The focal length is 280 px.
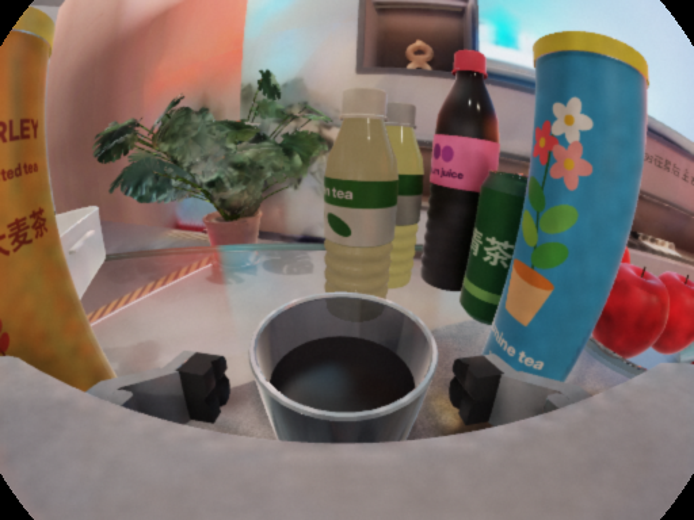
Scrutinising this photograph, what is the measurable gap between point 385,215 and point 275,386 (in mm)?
124

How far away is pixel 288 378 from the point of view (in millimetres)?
97

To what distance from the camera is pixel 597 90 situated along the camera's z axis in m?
0.068

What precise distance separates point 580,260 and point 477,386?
8.2 cm

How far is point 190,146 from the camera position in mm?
662

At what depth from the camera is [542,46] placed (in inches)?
3.27

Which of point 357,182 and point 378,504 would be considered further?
point 357,182

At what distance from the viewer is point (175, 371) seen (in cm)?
6.5

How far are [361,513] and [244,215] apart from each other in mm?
1267

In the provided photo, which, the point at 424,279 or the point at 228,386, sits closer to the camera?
the point at 228,386

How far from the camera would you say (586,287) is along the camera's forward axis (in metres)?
0.098

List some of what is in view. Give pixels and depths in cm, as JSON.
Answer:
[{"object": "blue tea caddy", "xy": [591, 217], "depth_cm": 8.8}, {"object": "potted plant", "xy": [197, 155], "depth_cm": 66.6}]

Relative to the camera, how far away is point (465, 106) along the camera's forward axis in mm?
191

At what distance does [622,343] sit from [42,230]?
326 mm

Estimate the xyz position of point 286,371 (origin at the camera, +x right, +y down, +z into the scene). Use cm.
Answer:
(-2.3, 4.3, 10.0)

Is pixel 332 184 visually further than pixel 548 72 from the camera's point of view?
Yes

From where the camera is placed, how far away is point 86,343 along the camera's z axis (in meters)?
0.079

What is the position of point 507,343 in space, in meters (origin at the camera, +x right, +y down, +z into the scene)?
(0.091, 0.047, 0.137)
